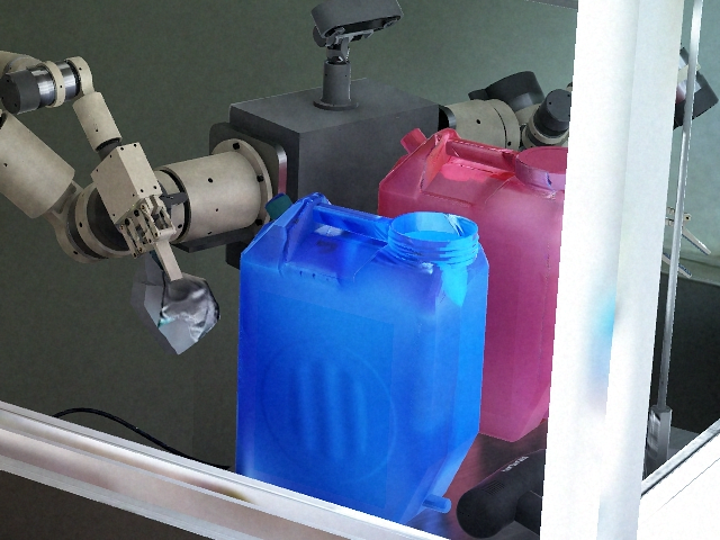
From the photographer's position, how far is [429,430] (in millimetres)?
3232

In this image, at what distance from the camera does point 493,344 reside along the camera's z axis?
140.53 inches

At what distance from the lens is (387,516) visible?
329.7 cm

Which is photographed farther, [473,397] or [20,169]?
[20,169]

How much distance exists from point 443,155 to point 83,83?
21.49 inches

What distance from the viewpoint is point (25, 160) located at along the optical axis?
360.4cm

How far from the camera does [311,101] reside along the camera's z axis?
3.877 metres

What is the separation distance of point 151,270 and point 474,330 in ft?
1.478

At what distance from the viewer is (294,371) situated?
3.308 m

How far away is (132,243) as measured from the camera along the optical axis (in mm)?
3402

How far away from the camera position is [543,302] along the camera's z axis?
3.502 metres

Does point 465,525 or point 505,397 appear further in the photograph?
point 505,397

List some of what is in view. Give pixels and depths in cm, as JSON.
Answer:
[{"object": "blue jerrycan", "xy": [348, 396], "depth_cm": 327.3}, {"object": "crumpled grey sheet", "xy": [181, 323], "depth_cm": 336.8}]

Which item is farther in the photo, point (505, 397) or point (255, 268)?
point (505, 397)

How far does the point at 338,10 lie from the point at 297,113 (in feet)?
0.598

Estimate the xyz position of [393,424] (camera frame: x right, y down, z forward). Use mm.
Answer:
(44, 204, 3248)

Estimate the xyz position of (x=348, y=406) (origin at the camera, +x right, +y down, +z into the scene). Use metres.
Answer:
(-0.016, 0.182, 3.278)

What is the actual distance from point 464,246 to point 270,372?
0.339 metres
